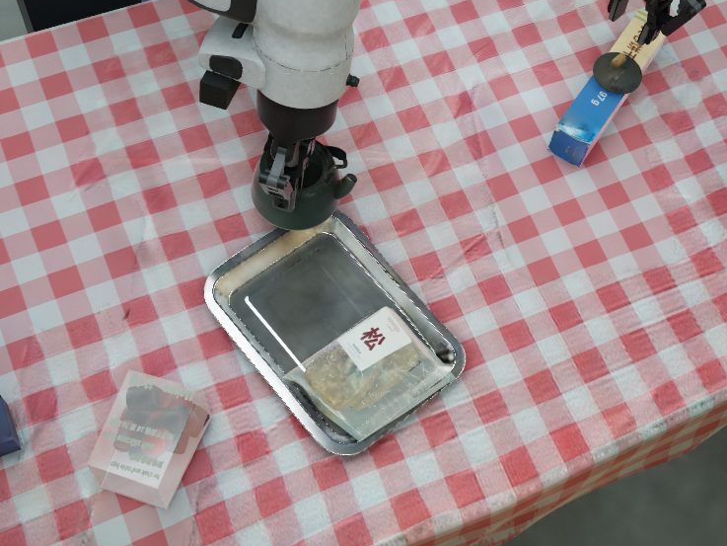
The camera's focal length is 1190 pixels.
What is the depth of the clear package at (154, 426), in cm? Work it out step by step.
Actual size: about 12.1 cm
Edges: (124, 495), (175, 382)
Size in the image = sqrt((175 - 124)^2 + (495 - 382)^2) = 124 px
Distance = focal length * actual size / size in the image = 1190 * 12.1 / 124 = 116.1 cm
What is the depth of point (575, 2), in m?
1.508
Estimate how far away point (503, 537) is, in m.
1.319
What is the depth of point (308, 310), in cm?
126.8
